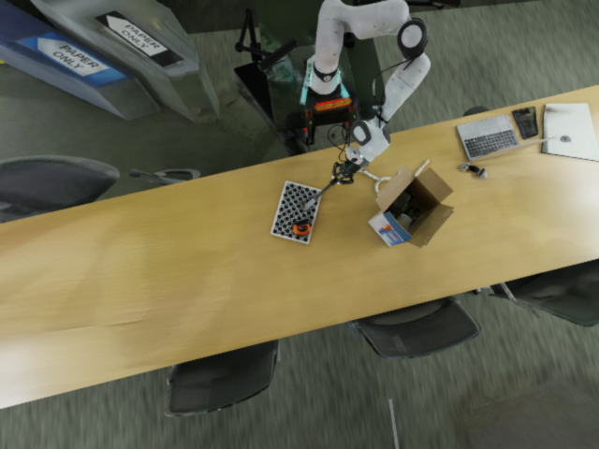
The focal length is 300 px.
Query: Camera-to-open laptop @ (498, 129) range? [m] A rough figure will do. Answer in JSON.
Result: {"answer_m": 1.7}
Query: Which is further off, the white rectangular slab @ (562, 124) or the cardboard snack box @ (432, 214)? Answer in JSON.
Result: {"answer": "white rectangular slab"}
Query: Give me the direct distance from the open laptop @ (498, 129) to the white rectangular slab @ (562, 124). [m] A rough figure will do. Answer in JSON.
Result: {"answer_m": 0.4}
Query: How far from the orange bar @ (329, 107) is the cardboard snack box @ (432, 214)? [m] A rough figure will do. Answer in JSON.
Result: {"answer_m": 0.7}
